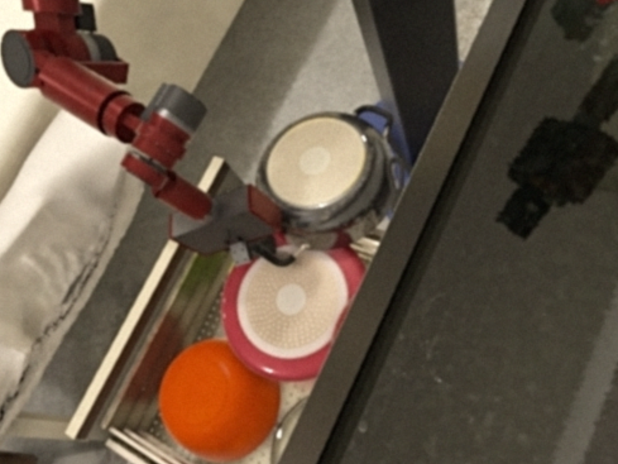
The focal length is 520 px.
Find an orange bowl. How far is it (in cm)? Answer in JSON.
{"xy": [193, 400], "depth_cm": 85.8}
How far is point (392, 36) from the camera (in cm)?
102.3
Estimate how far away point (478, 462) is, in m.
0.449
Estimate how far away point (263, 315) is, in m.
0.867
